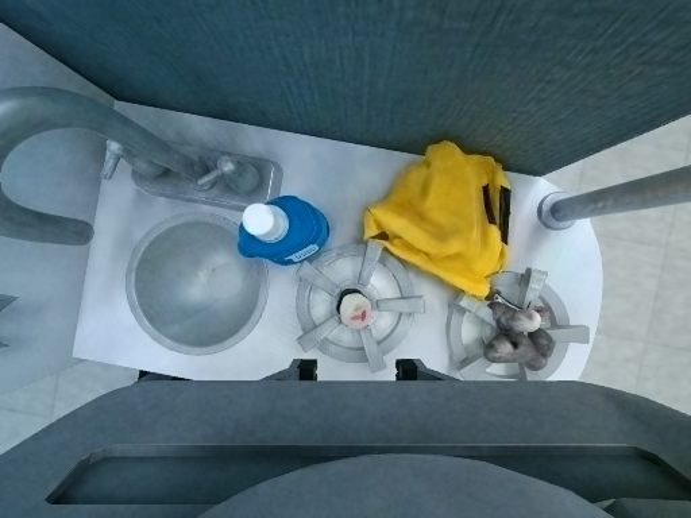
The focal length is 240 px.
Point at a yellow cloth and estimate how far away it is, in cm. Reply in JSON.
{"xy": [459, 221], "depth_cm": 20.8}
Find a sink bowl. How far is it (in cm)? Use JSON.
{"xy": [223, 304], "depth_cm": 32.0}
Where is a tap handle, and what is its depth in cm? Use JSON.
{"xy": [240, 170], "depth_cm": 21.6}
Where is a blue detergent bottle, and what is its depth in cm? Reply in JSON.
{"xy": [304, 229], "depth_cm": 17.3}
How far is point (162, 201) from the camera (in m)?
0.264
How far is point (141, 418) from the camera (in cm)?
7.4
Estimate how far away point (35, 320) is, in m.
0.230
